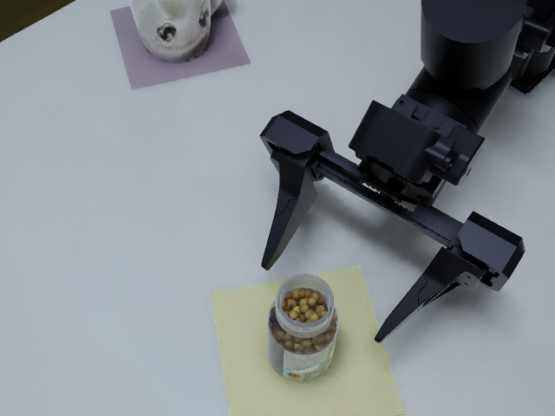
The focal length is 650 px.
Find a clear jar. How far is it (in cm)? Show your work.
Position in the image: (304, 339)
Endpoints: (267, 328), (337, 328)
Size in the image = 337 - 267 = 70 px
True size ≈ 4.6 cm
Depth = focal length × true size / size in the image = 650 × 4.6 / 70 = 42.7 cm
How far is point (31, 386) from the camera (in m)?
0.46
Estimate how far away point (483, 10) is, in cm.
35.5
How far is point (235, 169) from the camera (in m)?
0.56
